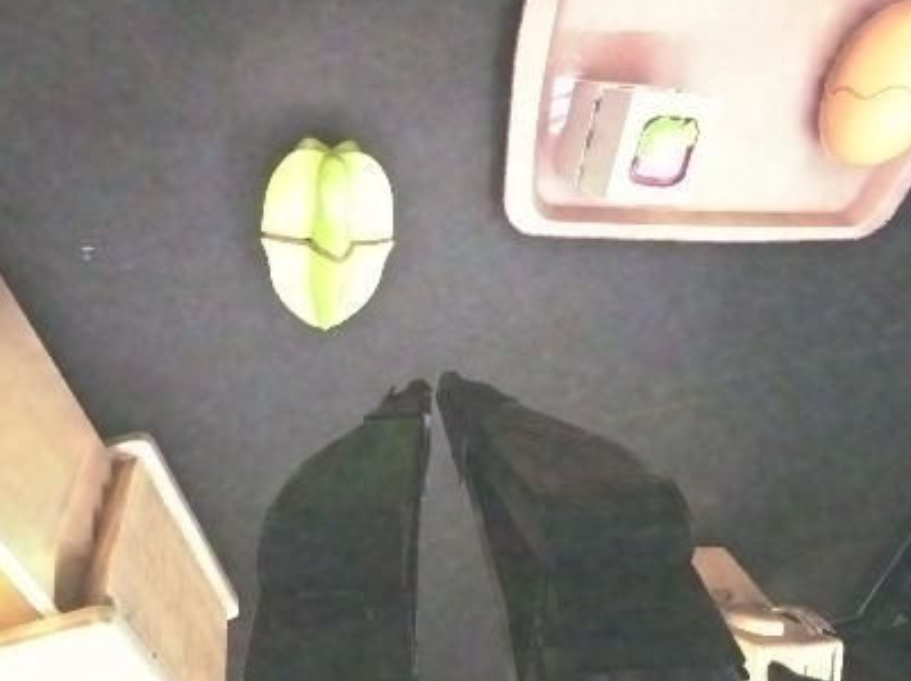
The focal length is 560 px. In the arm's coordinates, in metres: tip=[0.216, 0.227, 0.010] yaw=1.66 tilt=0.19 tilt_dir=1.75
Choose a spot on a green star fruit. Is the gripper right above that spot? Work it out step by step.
Green star fruit: at (353, 191)
Spot straight below the gripper: (372, 263)
Gap right in the image: about -0.004 m
Gap up in the image: about 0.030 m
Image right, in the arm's axes = (cos(yaw), sin(yaw)) = (cos(1.66), sin(1.66)) = (-0.089, 0.996)
Image up, in the arm's axes = (-sin(yaw), cos(yaw)) = (-0.996, -0.089)
Move = gap right * image right + gap up * image up = -0.004 * (-0.089, 0.996) + 0.030 * (-0.996, -0.089) = (-0.030, -0.007) m
Goal = tip + move = (0.216, 0.227) + (-0.030, -0.007) = (0.186, 0.220) m
Distance to move = sqrt((-0.030)^2 + (-0.007)^2) = 0.031 m
Lined up (within 0.02 m)? 0.031 >= 0.02, so no
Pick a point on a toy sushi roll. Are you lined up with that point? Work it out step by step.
Toy sushi roll: at (673, 135)
Spot straight below the gripper: (372, 263)
Gap right in the image: about 0.113 m
Gap up in the image: about 0.039 m
Image right, in the arm's axes = (cos(yaw), sin(yaw)) = (cos(1.66), sin(1.66)) = (-0.089, 0.996)
Image up, in the arm's axes = (-sin(yaw), cos(yaw)) = (-0.996, -0.089)
Move = gap right * image right + gap up * image up = 0.113 * (-0.089, 0.996) + 0.039 * (-0.996, -0.089) = (-0.049, 0.109) m
Goal = tip + move = (0.216, 0.227) + (-0.049, 0.109) = (0.167, 0.336) m
Distance to move = sqrt((-0.049)^2 + 0.109^2) = 0.120 m
Lined up (within 0.02 m)? 0.120 >= 0.02, so no
